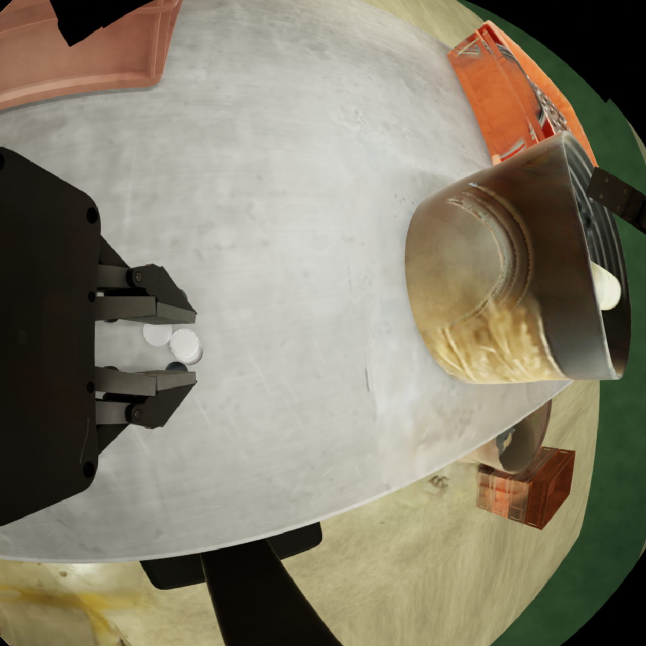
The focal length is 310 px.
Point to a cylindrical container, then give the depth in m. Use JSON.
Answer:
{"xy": [520, 256], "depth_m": 0.171}

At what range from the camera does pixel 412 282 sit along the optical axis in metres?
0.264

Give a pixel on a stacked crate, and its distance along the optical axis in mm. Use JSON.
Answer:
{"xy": [557, 468], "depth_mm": 1173}

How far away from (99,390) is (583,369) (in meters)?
0.275

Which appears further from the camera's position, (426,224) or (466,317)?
(426,224)

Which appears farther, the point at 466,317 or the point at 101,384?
the point at 466,317

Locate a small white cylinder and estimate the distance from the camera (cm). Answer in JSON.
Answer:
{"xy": [185, 350], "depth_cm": 18.3}

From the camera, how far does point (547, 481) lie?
1.106 m

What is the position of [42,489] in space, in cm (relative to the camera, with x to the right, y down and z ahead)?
(-6.3, 3.7, 4.2)

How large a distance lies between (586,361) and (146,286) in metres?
0.261

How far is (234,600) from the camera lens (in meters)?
0.342

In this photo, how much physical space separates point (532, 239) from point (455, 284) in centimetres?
7.4

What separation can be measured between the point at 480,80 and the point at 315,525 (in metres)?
1.155

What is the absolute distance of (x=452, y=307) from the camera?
23.1 centimetres

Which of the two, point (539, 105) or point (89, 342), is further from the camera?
point (539, 105)

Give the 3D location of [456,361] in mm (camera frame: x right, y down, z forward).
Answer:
(120, 34, 260)

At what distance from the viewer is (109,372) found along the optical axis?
8.8 centimetres

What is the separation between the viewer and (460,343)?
0.241 m

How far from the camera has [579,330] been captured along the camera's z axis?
0.149 meters

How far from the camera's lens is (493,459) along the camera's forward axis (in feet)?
3.536
